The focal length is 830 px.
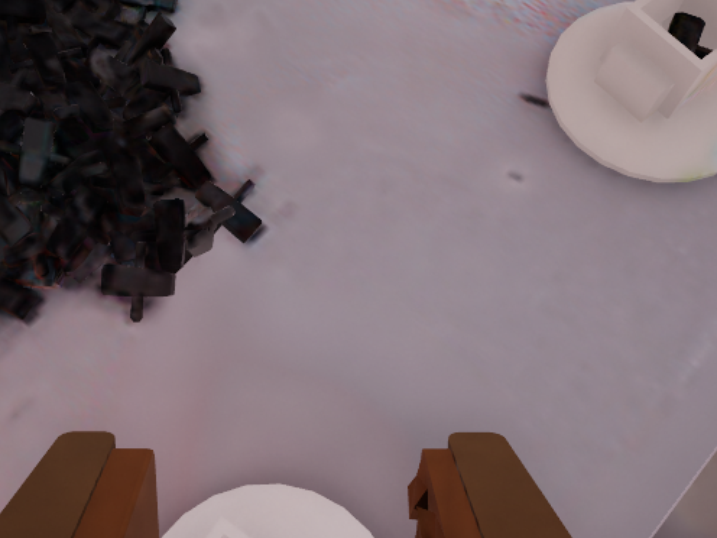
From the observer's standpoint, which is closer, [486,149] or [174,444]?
[174,444]

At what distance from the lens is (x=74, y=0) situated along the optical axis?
0.436 feet

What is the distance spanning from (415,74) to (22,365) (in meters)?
0.075

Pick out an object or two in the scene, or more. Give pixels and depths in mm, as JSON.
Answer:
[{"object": "white housing", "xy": [635, 83], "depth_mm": 123}]

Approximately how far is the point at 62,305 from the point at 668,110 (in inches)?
3.61

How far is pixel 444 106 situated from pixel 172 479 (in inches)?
2.75

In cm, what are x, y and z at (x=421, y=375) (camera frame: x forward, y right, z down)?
(11.4, 0.8, 1.5)

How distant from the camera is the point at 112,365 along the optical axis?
11.2 cm

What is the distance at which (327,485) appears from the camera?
10.7cm

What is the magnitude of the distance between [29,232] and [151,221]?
0.68 inches

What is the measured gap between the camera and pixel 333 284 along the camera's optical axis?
119 millimetres

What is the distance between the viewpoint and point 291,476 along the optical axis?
0.352ft

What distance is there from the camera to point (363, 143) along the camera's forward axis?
12.9cm

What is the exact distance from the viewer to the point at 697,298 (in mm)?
121

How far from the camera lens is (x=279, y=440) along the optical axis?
109 mm

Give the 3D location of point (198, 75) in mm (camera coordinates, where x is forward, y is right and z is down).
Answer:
(132, -26, -31)

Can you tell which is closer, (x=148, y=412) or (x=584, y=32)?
(x=148, y=412)
